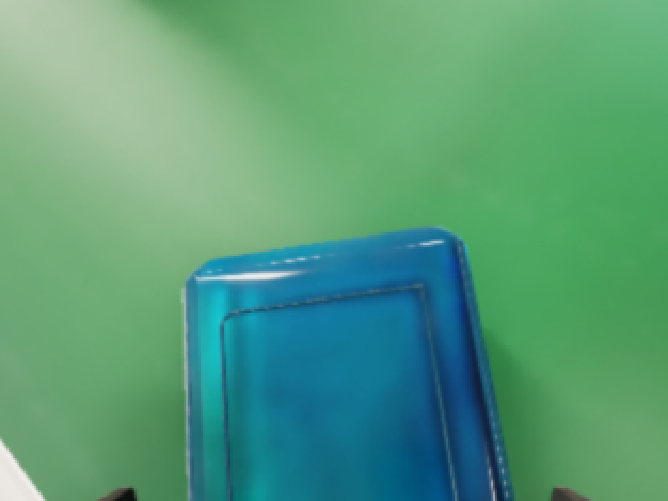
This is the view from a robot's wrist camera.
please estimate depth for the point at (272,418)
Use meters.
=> 0.136 m
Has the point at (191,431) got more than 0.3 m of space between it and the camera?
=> Nope
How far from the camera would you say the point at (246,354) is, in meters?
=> 0.145 m
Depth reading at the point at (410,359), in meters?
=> 0.138 m
